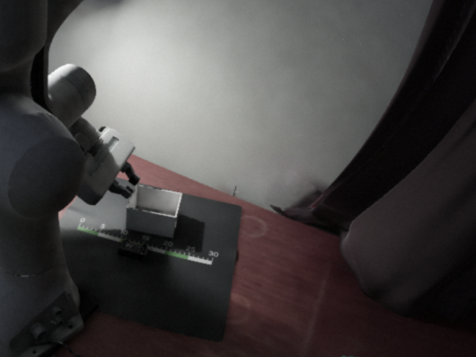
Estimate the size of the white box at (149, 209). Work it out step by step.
Actual span ≈ 11.4 cm
Endpoints: (127, 205), (178, 215)
Span in pixels = √((178 - 127)² + (215 - 205)²) = 52 px
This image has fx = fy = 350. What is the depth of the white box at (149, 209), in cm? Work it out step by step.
Depth = focal length × actual span / span in pixels = 350 × 11.4 / 52 = 76.7 cm
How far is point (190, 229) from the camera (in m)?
0.783
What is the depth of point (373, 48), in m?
0.638
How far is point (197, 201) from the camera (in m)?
0.874
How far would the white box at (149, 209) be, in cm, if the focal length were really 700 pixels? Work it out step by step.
Depth = focal length × actual span / span in pixels = 700 × 11.4 / 52 = 153.5 cm
